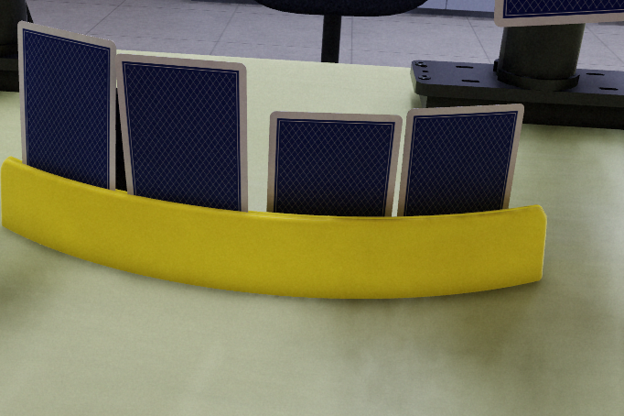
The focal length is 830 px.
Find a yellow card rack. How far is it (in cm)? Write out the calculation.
Pixel: (128, 236)
Endpoints: (1, 212), (543, 262)
Size in the image = sqrt((543 - 1)^2 + (262 - 212)^2) = 544 px
Actual size ≈ 29.9 cm
Depth = focal length * actual size / size in the image = 830 * 29.9 / 544 = 45.6 cm
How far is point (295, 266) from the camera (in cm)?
41.6
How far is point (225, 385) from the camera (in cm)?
36.0
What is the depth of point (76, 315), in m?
0.403
